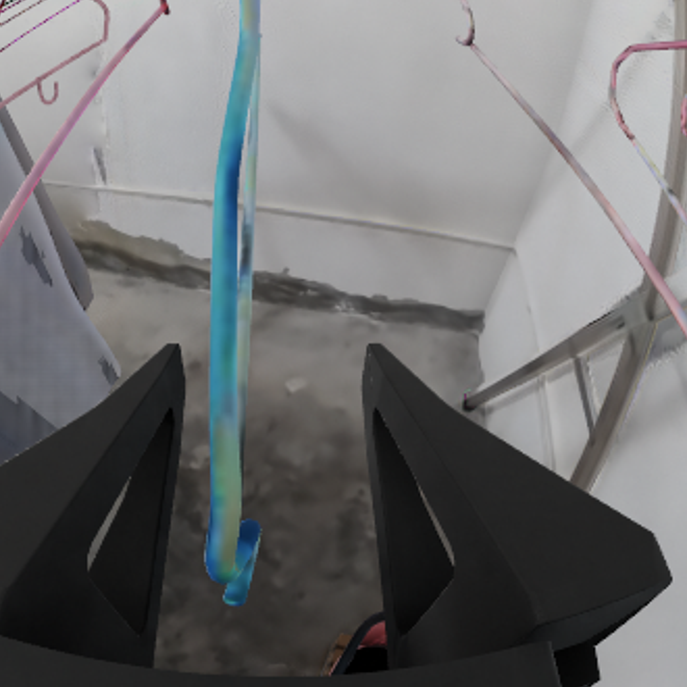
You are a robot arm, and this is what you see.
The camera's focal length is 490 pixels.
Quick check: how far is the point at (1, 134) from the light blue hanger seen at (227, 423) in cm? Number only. 46.3
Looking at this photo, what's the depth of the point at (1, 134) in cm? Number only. 36.3
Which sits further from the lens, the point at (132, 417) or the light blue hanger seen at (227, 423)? light blue hanger seen at (227, 423)
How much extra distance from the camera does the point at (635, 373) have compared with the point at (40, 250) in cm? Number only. 15.6
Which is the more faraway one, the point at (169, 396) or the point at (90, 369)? point at (90, 369)
